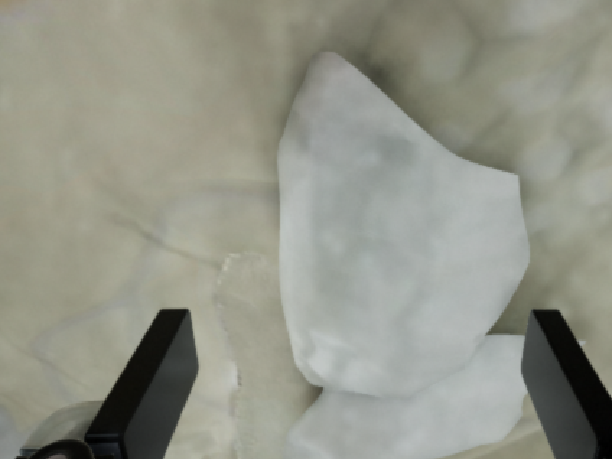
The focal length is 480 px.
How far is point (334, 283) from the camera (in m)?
0.150
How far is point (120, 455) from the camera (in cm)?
8.8
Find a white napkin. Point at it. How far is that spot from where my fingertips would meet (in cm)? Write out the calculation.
Where the fingertips would meet: pixel (358, 304), depth ≈ 13.6 cm
White napkin: pixel (397, 319), depth ≈ 14.9 cm
Forward = object depth − fingertip depth = 14.9 − 13.6 = 1.3 cm
Right of the fingertips ≈ 1.2 cm
Down from the fingertips ≈ 0.9 cm
Distance = √(forward² + right² + down²) = √(1.3² + 1.2² + 0.9²) = 2.0 cm
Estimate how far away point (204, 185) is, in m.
0.160
